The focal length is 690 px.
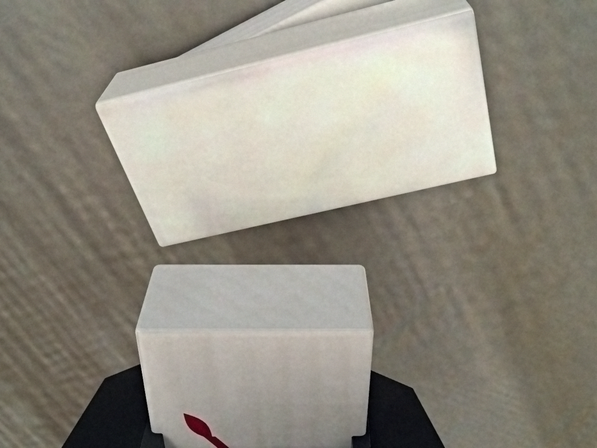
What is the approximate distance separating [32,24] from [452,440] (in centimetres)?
15.0

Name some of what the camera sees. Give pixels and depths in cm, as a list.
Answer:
- wooden cuboid (292, 131): 11.1 cm

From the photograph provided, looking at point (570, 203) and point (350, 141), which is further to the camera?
point (570, 203)

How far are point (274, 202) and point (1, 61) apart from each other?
0.065 meters

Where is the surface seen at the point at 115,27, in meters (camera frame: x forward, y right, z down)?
(0.134, -0.035, -0.038)

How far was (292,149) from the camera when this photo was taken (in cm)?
11.2

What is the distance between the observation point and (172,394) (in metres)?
0.088

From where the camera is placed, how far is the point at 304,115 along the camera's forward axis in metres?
0.109

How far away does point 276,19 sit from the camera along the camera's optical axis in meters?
0.120

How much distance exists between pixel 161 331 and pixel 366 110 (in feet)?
0.160

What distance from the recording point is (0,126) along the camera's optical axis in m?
0.145

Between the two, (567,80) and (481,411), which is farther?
(481,411)

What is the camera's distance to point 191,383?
0.285 feet

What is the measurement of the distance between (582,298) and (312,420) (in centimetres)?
10.3

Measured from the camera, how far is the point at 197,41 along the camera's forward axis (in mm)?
135

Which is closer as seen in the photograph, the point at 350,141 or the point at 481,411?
the point at 350,141

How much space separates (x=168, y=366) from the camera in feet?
0.279

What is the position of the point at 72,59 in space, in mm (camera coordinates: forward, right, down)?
(137, -45, -32)
